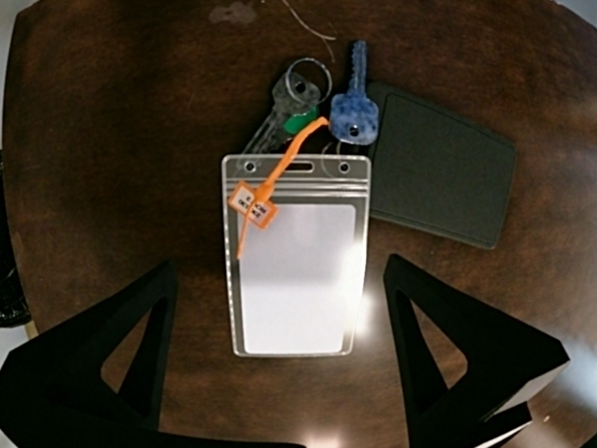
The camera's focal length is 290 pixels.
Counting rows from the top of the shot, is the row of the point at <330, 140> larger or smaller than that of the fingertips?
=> Smaller.
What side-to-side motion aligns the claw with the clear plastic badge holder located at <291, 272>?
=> 6 millimeters to the right.
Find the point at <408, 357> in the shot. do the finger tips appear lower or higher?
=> Higher.
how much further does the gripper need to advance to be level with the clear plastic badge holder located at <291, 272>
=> 16 millimeters.
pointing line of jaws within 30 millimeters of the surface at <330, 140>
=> No.
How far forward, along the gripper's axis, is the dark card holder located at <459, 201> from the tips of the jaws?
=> 30 millimeters.
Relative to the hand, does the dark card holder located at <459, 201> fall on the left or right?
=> Right.
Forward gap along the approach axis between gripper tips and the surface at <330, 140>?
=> 47 millimeters.
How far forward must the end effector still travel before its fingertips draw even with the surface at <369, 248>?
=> 25 millimeters.
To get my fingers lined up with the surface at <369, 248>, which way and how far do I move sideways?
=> 46 millimeters to the right.
